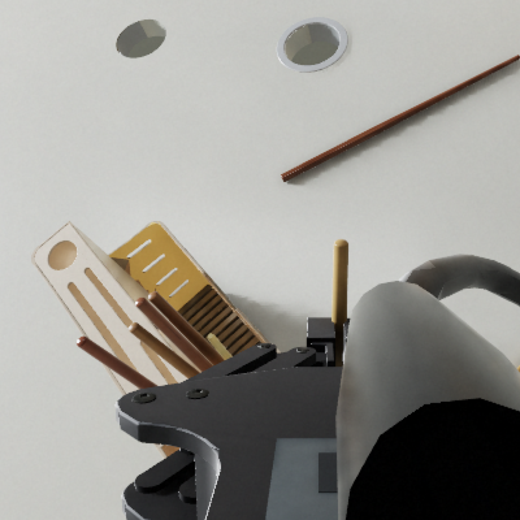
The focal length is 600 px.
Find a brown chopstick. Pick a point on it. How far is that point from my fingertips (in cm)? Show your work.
Where the fingertips would meet: at (338, 342), depth ≈ 18.7 cm
Brown chopstick: at (291, 173), depth ≈ 54.5 cm
Forward = object depth - fingertip depth = 54.5 - 18.7 = 35.8 cm
Right of the fingertips ≈ -3.0 cm
Down from the fingertips ≈ -10.4 cm
Total distance = √(forward² + right² + down²) = √(35.8² + (-3.0)² + (-10.4)²) = 37.4 cm
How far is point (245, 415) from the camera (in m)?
0.110
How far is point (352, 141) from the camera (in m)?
0.548
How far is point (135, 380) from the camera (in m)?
0.245
